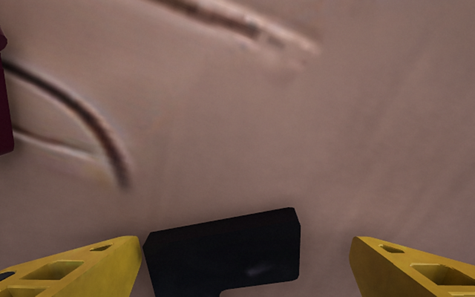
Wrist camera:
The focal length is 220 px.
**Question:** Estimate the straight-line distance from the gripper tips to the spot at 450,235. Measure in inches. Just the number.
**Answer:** 3.5

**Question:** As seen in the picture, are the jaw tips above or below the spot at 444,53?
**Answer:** Below

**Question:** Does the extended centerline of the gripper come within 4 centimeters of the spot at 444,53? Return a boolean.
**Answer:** False

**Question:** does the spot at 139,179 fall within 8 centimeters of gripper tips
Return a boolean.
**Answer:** True

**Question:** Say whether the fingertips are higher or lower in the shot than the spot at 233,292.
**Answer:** Higher

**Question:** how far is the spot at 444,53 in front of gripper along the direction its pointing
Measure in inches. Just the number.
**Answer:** 0.2

